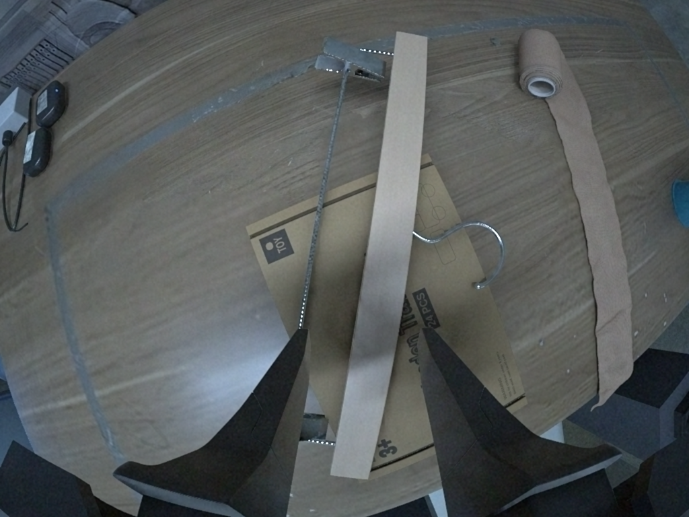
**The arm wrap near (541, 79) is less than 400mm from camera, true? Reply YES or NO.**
YES

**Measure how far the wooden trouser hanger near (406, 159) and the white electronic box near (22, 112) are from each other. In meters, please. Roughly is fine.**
about 0.60m

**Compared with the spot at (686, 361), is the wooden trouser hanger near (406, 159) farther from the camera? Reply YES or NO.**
NO

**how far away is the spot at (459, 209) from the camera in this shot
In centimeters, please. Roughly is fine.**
about 28cm

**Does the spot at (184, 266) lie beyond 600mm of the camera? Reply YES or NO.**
NO

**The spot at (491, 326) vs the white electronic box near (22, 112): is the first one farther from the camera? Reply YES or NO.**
NO

